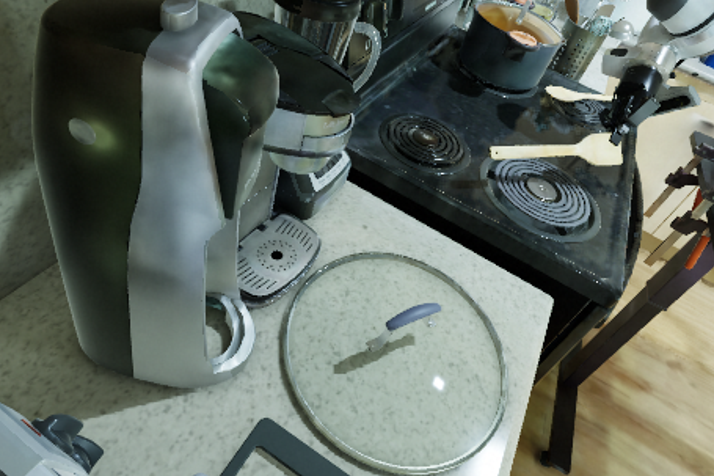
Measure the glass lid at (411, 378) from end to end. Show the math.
True size ≈ 30.5 cm
Opposite edges: (309, 276), (481, 449)
Size in pixels = sqrt((481 - 309)^2 + (449 - 276)^2) = 244 px
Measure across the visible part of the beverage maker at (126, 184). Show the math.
True size ≈ 16.5 cm
Opposite edges: (39, 176), (247, 196)
Size in pixels = sqrt((247 - 39)^2 + (196 - 176)^2) = 209 px
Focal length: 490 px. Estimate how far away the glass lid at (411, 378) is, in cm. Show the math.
Distance = focal length * true size / size in pixels = 490 * 30.5 / 244 = 61.2 cm
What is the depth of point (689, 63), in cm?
193.8
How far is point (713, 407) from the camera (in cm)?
181.0
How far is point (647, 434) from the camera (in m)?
1.658
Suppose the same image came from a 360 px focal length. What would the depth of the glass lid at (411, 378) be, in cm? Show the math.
Distance = focal length * true size / size in pixels = 360 * 30.5 / 244 = 45.0 cm
